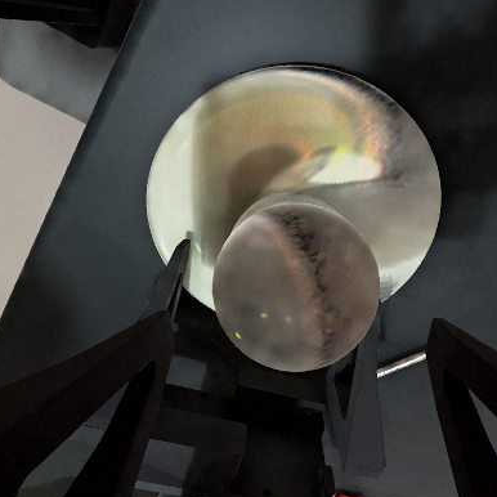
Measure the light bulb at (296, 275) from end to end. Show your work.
True size ≈ 5.3 cm
Endpoints: (296, 203), (296, 371)
Size in pixels = 371 - 203 = 168 px
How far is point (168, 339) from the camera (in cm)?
11.2
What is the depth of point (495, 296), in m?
0.223
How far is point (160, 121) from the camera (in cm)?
17.6
